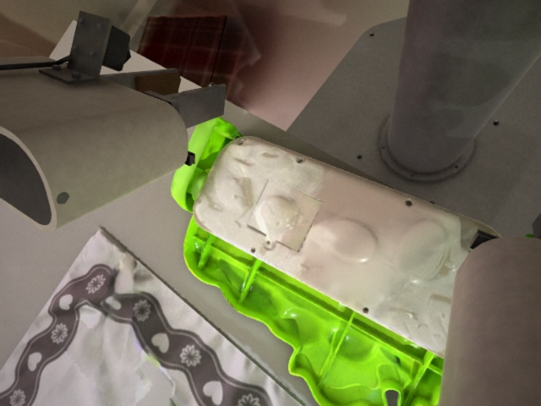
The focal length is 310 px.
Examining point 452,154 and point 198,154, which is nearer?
point 198,154

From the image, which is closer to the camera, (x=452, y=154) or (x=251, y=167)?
(x=251, y=167)

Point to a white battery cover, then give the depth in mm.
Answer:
(284, 222), 280 mm

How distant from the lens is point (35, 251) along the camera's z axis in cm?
42.6

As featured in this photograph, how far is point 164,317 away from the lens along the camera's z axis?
0.349m

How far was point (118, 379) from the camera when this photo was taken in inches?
13.76

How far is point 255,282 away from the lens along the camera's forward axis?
0.320m

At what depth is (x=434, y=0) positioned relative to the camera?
0.294 metres

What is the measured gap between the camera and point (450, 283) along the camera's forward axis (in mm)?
235

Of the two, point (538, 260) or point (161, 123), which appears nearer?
point (538, 260)

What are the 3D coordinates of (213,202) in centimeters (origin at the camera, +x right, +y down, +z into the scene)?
(-5.6, 0.0, 30.9)

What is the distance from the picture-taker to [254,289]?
1.059 ft

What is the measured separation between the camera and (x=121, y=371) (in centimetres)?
35.0

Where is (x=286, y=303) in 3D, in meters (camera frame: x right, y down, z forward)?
(0.015, 0.097, 0.304)

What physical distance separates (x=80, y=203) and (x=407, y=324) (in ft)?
0.765

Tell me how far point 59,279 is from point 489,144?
814mm

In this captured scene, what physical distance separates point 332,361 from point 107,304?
266 mm

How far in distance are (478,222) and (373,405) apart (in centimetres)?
17.2
